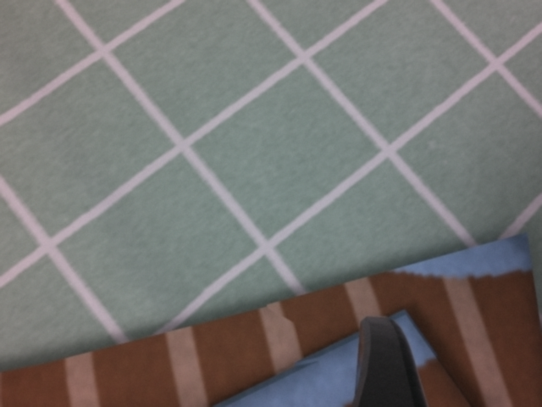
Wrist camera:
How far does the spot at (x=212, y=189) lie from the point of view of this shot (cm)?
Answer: around 17.5 centimeters
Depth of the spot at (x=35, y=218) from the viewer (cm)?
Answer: around 16.9 centimeters
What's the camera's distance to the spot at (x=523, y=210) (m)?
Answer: around 0.180 meters
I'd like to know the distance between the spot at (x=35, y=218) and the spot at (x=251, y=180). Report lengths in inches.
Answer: around 2.4 inches
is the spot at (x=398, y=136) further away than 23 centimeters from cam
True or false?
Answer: false
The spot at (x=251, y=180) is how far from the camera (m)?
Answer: around 0.176 meters
